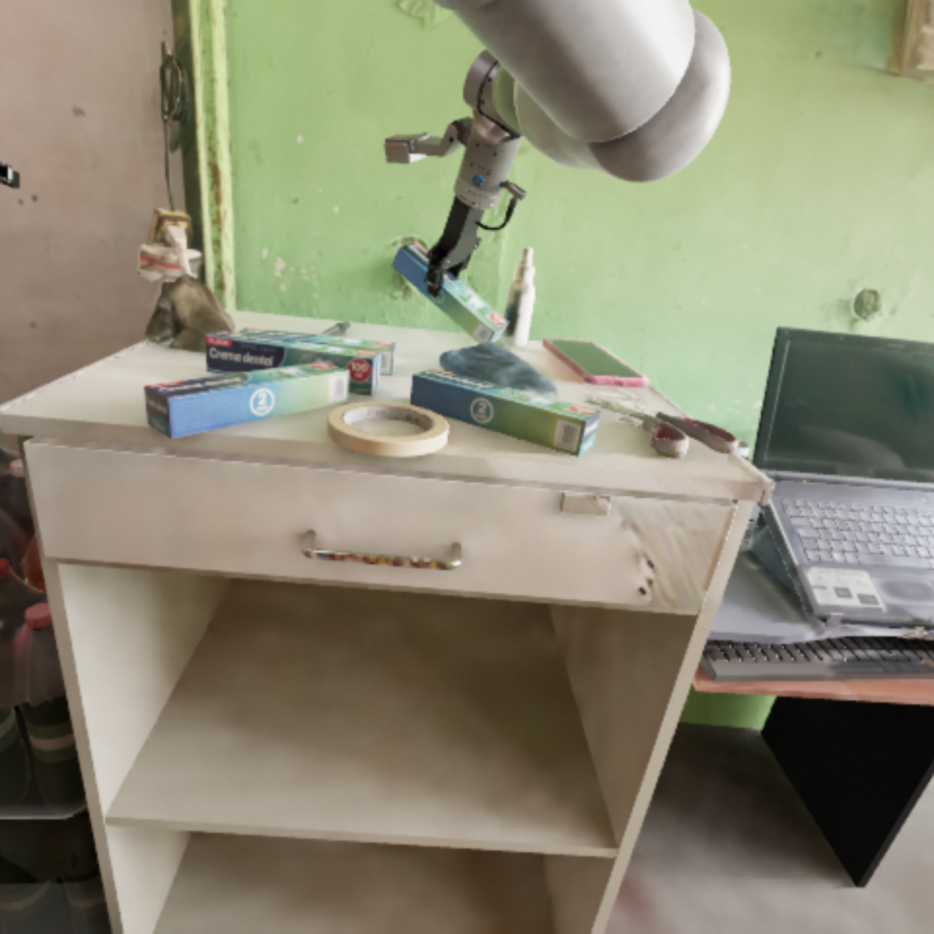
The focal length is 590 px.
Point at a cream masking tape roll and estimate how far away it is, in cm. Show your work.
Position in the image: (345, 434)
Edge pixels: (326, 429), (447, 429)
Apparent span = 447 - 326 = 121 px
True span ≈ 10.2 cm
Distance from the camera = focal length × true span / apparent span = 590 × 10.2 / 121 = 49.7 cm
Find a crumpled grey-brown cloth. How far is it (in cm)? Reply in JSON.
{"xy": [197, 318], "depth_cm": 71.7}
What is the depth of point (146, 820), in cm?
69.3
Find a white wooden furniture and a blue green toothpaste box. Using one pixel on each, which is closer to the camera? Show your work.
White wooden furniture: pixel (440, 530), depth ≈ 51.7 cm
Blue green toothpaste box: pixel (189, 415), depth ≈ 46.8 cm
Comparison: 46.8 < 51.7
Closer: blue green toothpaste box
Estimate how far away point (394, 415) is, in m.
0.555
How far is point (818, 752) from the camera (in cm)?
126.6
